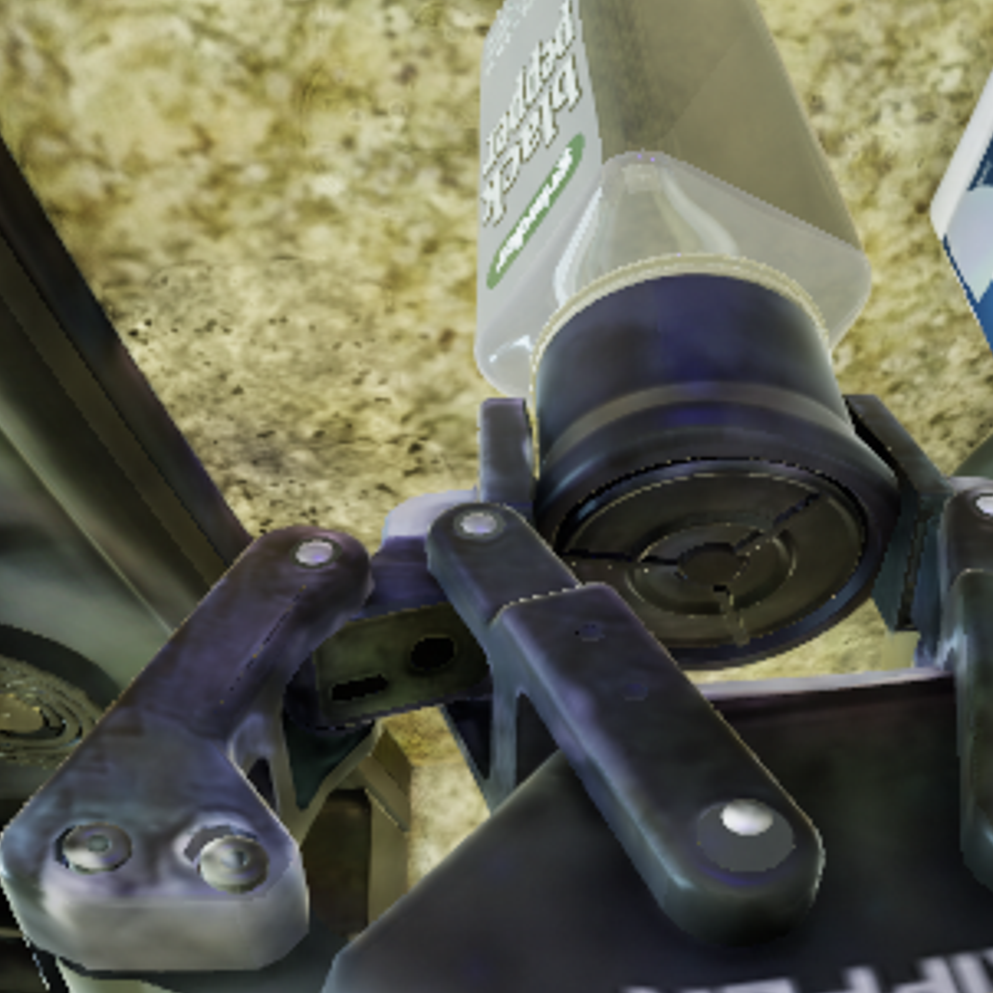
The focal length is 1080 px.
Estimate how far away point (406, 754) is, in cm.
67.7
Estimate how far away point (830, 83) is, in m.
0.334
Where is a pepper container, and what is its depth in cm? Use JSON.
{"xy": [619, 310], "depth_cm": 15.2}
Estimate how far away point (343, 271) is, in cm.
38.9
